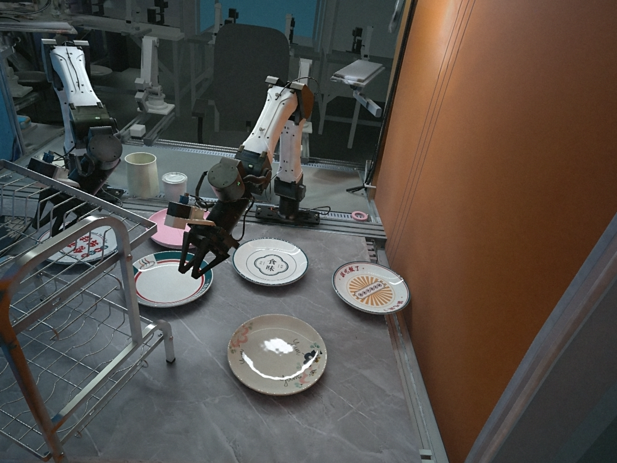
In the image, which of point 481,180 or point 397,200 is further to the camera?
point 397,200

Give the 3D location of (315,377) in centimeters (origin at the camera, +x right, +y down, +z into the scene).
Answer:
(1.3, 27.6, 75.3)

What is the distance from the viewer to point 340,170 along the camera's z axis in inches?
64.71

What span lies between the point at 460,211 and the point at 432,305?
0.219 m

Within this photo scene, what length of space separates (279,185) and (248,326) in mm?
453

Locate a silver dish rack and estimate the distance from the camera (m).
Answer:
(31,388), 0.442 m

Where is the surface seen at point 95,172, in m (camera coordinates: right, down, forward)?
(-0.432, -0.120, 0.807)

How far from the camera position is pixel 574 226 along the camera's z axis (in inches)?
18.18

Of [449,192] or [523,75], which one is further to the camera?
[449,192]

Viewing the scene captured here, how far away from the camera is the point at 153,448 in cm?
63.2

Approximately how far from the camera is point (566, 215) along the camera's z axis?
0.475 metres

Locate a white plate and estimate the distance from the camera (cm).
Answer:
[273,258], 107.3 cm

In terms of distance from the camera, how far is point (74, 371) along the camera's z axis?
0.722 m

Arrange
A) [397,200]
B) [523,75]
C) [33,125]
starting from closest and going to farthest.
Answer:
[523,75], [397,200], [33,125]

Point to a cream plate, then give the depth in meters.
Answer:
[255,360], 0.785 meters

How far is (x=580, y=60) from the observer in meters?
0.468

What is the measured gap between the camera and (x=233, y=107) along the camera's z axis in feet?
8.350

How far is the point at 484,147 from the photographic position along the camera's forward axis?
68.2cm

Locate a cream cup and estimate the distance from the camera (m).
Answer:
[149, 186], 1.242 m

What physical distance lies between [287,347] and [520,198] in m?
0.517

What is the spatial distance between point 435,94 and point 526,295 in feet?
1.985
